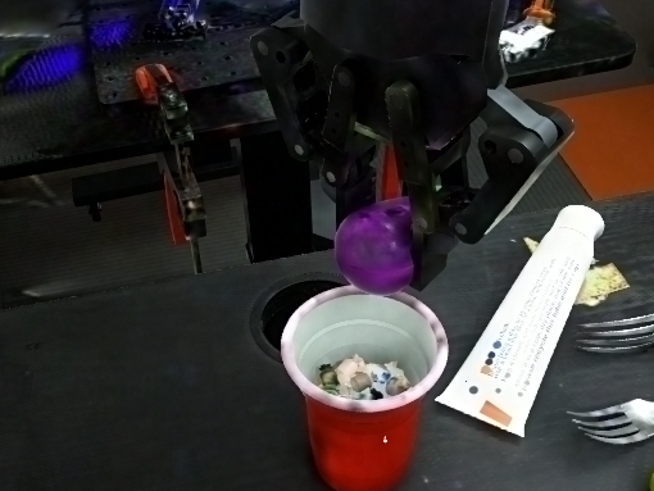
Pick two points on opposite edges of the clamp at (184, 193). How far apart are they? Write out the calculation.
True size ≈ 18.2 cm
Endpoints: (155, 64), (202, 270)
Apparent size = √((202 - 155)² + (270 - 64)²) = 211 px
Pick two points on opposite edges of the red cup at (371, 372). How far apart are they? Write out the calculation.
True size ≈ 10.7 cm
Endpoints: (345, 286), (403, 474)
Apparent size = √((403 - 345)² + (474 - 286)²) = 197 px
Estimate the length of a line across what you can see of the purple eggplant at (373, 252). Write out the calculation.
True size ≈ 4.1 cm
Endpoints: (372, 204), (375, 296)
Apparent size = √((375 - 372)² + (296 - 204)²) = 92 px
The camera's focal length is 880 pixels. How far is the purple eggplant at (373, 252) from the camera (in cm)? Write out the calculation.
Distance = focal length × true size / apparent size = 880 × 4.1 / 92 = 39.2 cm
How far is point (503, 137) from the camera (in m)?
0.306
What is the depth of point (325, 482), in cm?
48.8
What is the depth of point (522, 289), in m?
0.544
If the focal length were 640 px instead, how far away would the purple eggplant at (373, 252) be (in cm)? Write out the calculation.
Distance = focal length × true size / apparent size = 640 × 4.1 / 92 = 28.5 cm
